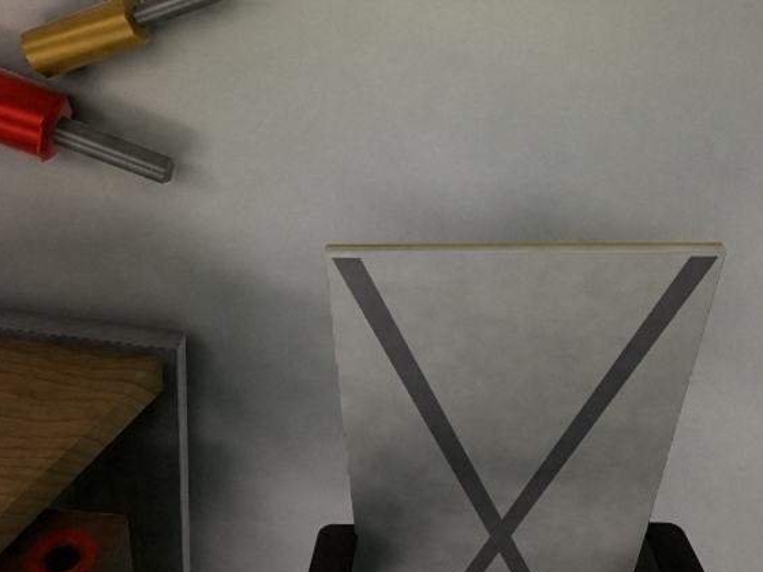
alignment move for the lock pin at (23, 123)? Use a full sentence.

In the wrist camera view, aligning the jaws with the lock pin at (23, 123) takes a move of 4.1 in to the left and 3.1 in up.

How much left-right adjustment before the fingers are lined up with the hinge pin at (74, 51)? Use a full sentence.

The left/right displacement of the hinge pin at (74, 51) relative to the tool tip is 3.6 in to the left.

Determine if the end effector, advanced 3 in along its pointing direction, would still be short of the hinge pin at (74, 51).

no

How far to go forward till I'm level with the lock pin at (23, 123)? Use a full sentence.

Along the gripper's pointing direction, the lock pin at (23, 123) lies ahead of the fingertips by 2.1 in.

